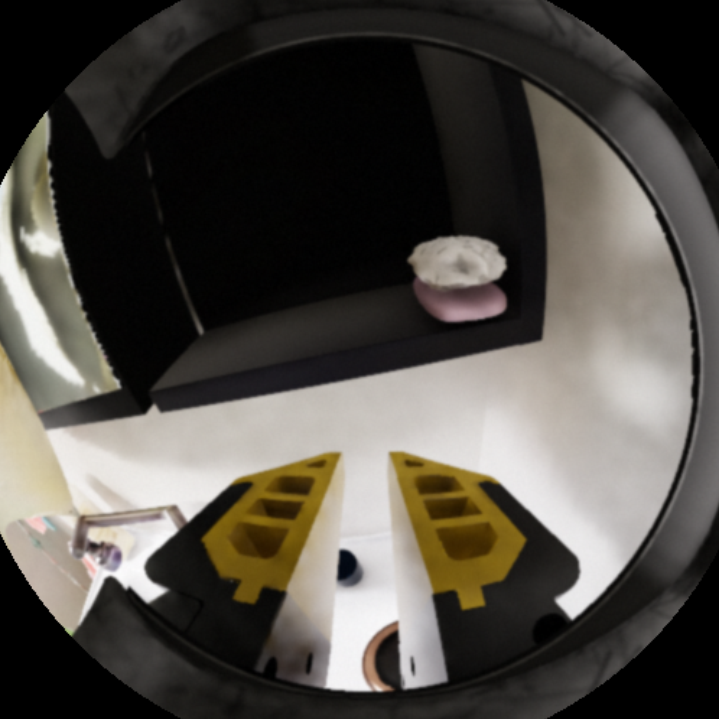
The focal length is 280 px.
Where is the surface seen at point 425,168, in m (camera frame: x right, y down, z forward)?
(0.045, -0.132, 0.157)

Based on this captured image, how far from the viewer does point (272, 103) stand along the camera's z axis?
0.126 meters

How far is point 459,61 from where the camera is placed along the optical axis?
7.4 cm

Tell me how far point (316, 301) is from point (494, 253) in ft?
0.430

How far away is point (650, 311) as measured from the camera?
0.059 meters

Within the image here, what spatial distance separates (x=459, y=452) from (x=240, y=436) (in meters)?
0.248

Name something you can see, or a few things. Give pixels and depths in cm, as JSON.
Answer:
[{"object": "grey tap", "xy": [100, 521], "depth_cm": 23.4}]

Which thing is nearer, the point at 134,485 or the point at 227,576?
the point at 227,576

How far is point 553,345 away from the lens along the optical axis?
132mm

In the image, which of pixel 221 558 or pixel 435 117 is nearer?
pixel 221 558

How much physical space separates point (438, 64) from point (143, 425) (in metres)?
0.441

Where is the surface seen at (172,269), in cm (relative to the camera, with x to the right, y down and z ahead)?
(-15.1, -7.2, 18.0)

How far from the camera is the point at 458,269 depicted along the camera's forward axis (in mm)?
113

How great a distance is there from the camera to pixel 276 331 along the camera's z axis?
0.548 feet

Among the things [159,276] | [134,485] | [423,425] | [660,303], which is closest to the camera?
[660,303]

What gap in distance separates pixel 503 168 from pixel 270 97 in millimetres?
161

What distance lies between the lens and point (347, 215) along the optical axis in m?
0.173

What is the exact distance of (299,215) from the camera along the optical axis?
6.74 inches
